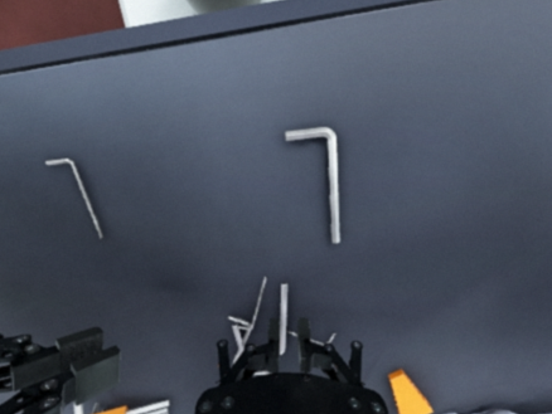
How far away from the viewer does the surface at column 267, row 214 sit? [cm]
approx. 17.5 centimeters

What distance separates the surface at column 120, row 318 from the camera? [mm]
approx. 204 millimeters

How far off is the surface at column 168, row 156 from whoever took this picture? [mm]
approx. 169 millimeters

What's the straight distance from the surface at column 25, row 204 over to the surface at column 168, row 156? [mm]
approx. 118 millimeters

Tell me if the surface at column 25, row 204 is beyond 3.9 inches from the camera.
yes

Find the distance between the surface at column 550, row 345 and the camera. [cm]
approx. 18.8 centimeters

